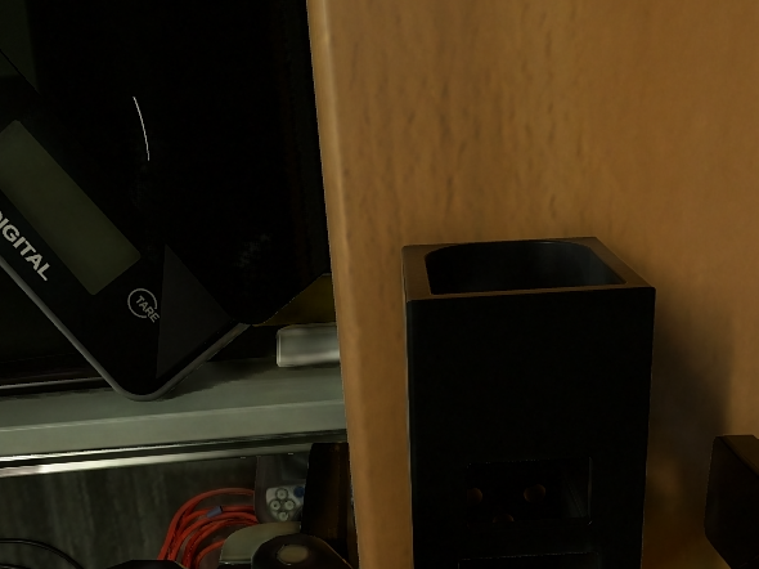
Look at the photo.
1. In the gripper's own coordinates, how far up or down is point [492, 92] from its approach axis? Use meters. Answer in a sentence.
The up/down offset of point [492, 92] from the tool axis, in the gripper's own frame, is 0.070 meters up.
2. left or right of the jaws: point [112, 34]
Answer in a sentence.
To line up with point [112, 34], the gripper must shift left.
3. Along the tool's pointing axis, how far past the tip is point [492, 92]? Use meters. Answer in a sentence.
Along where the gripper points, the separation between its tips and point [492, 92] is 0.034 meters.
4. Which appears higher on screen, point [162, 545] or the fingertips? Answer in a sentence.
In the picture, the fingertips appear higher than point [162, 545].
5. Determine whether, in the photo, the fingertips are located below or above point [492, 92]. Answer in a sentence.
The fingertips appear below point [492, 92] in the photo.
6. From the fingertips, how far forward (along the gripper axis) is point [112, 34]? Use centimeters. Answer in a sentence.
The axial distance from the jaws to point [112, 34] is 14.5 centimeters.
